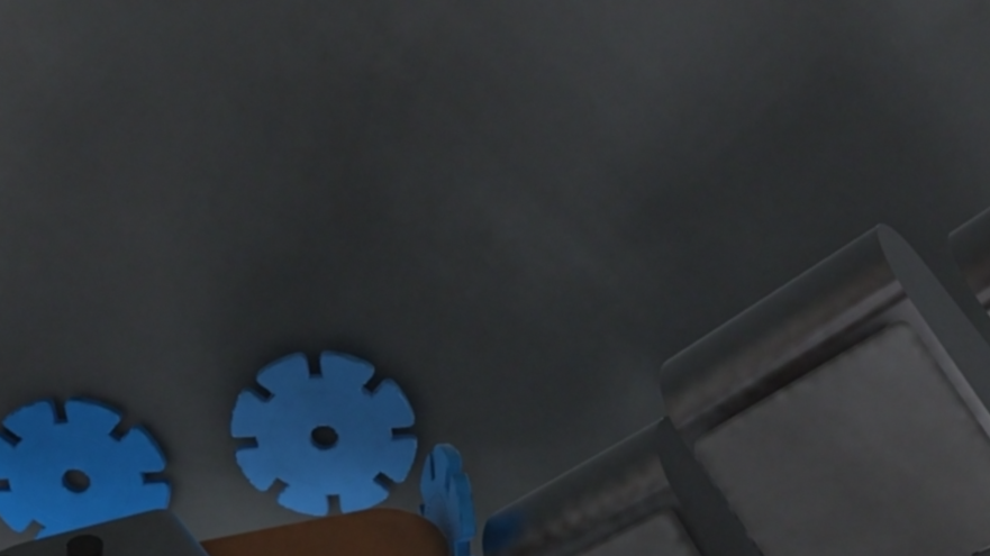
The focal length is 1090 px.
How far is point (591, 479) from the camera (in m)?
0.13
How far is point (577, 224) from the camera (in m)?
0.18
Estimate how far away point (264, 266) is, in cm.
17.9
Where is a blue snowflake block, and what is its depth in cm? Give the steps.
Position in the image: (320, 398)
Endpoints: (256, 439), (413, 423)
Apparent size = √((413 − 256)² + (439 − 423)²) = 158 px
Actual size ≈ 2.7 cm
Depth = focal length × actual size / apparent size = 1090 × 2.7 / 158 = 18.6 cm
